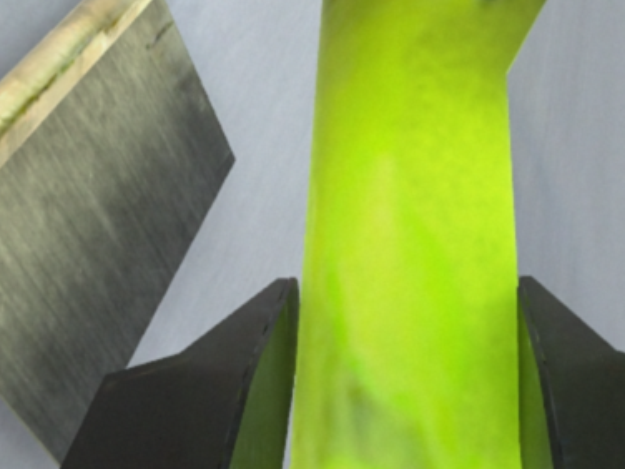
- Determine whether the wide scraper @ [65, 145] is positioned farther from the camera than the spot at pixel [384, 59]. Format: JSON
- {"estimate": true}
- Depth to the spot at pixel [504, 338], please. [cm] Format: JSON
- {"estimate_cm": 12.3}
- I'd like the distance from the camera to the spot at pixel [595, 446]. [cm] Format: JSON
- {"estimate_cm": 8.9}
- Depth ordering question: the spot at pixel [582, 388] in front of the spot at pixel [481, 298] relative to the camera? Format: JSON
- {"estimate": true}
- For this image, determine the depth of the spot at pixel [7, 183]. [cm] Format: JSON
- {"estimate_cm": 38.4}
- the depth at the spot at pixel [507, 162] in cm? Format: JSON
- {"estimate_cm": 12.8}
